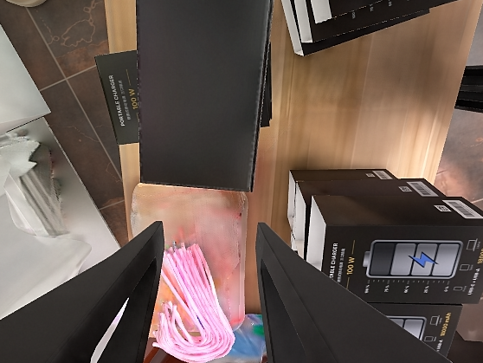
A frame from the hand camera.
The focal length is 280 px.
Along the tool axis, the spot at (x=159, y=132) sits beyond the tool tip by 4.2 cm.
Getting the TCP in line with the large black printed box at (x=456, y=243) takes 24.6 cm right and 12.6 cm down.
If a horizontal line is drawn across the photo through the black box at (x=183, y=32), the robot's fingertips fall below it.
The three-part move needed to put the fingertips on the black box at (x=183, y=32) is 1.1 cm left, 7.5 cm up and 4.8 cm forward.
